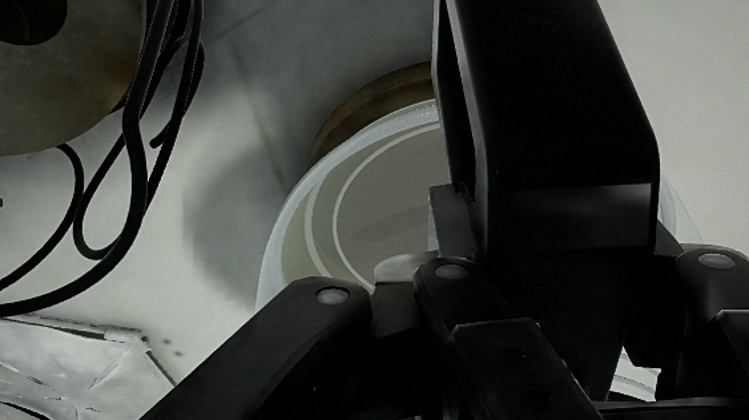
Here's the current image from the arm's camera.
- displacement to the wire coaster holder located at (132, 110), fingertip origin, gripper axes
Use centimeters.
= left: 7.8 / up: 2.4 / forward: 0.7
